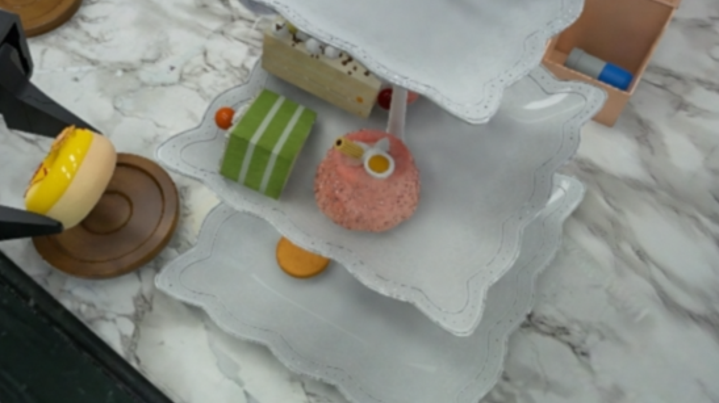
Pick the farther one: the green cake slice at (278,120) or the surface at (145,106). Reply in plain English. That would be the surface at (145,106).
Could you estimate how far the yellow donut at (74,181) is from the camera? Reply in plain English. About 37.3cm.
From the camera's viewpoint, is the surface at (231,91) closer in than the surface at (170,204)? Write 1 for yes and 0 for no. 1
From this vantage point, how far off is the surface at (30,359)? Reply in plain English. Somewhere near 43.1cm.
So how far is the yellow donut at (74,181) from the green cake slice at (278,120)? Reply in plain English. I get 13.2cm.
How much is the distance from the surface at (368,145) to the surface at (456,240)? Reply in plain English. Best guess: 7.0cm.
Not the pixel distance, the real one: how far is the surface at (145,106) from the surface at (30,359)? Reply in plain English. I'd say 23.2cm.
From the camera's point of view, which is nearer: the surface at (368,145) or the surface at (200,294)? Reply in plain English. The surface at (368,145) is closer.
